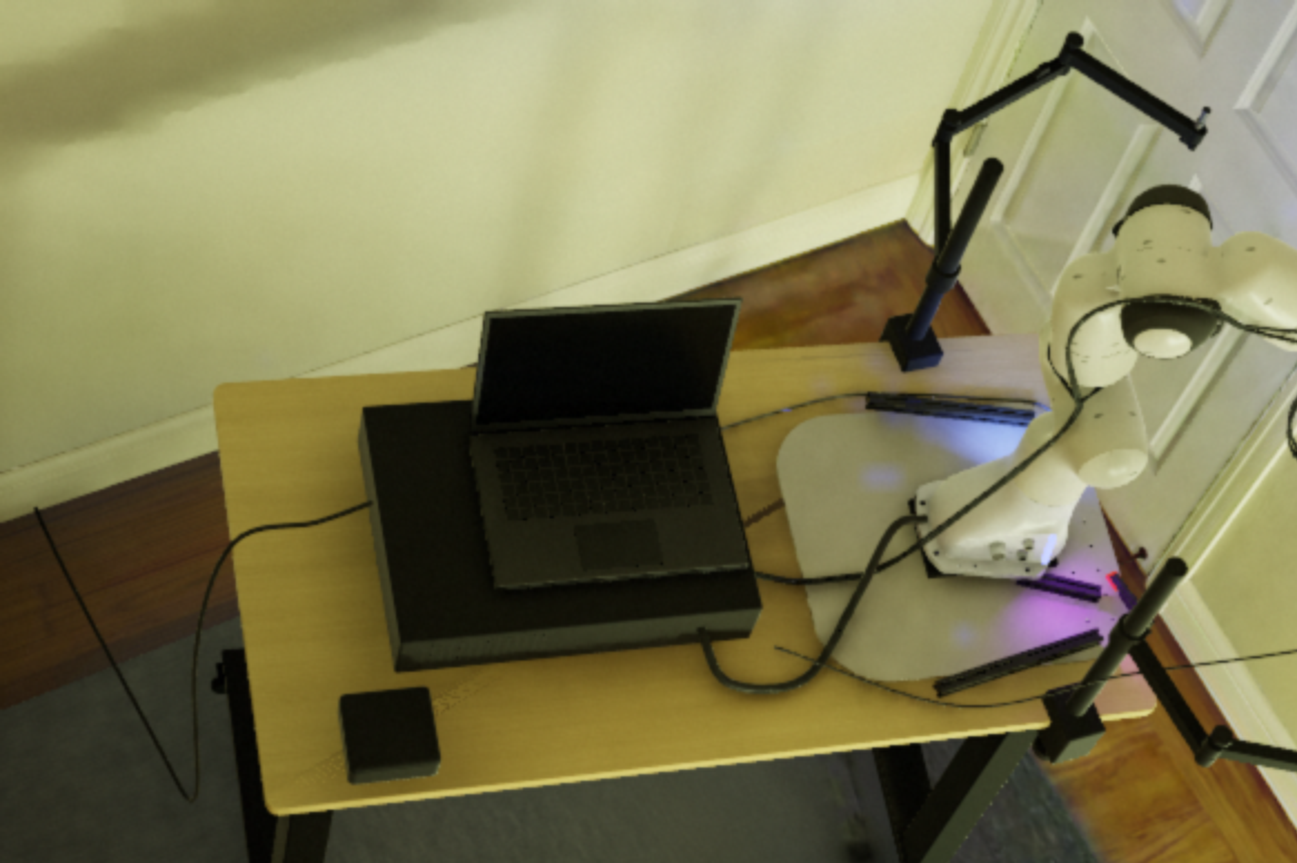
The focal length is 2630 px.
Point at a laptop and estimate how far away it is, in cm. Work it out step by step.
Pixel: (557, 537)
Opposite edges: (480, 513), (731, 491)
Size in the image = sqrt((731 - 480)**2 + (513 - 491)**2) = 252 px
Actual size ~ 34.0 cm
Distance = focal length * actual size / size in the image = 2630 * 34.0 / 252 = 354.8 cm
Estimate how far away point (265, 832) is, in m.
4.129
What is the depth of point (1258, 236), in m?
3.112
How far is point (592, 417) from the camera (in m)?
3.523
